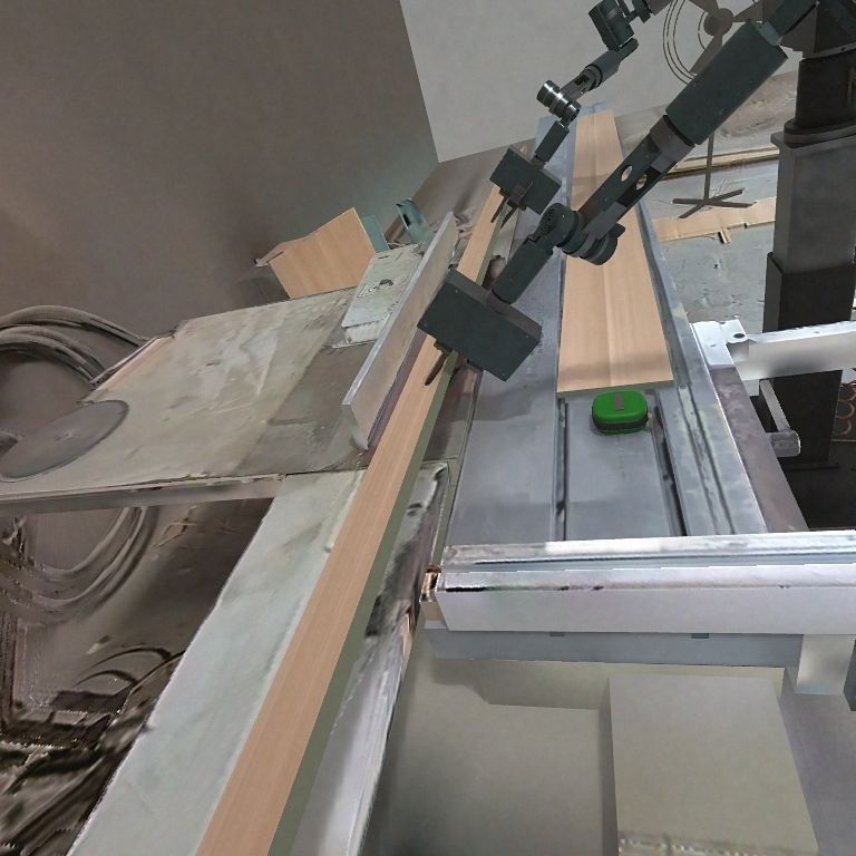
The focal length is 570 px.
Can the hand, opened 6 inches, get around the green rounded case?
yes
